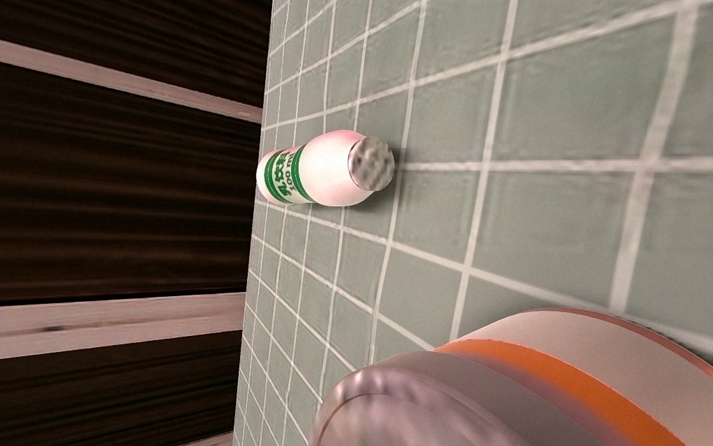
Query: Tell me the distance from the viewpoint to the spot at x=265, y=316.
Result: approx. 30.3 cm
Query: in the picture how much farther away the spot at x=131, y=375 is than the spot at x=695, y=12
Result: approx. 40.3 cm
Query: I want the depth gap: how far behind the spot at x=58, y=270 is the spot at x=25, y=72?
Result: approx. 22.1 cm
Query: Guess how far the spot at x=37, y=208 is from the lens.
Result: approx. 44.2 cm
Query: Checking: how far is the spot at x=335, y=86 from my camera right now?
Result: approx. 21.1 cm
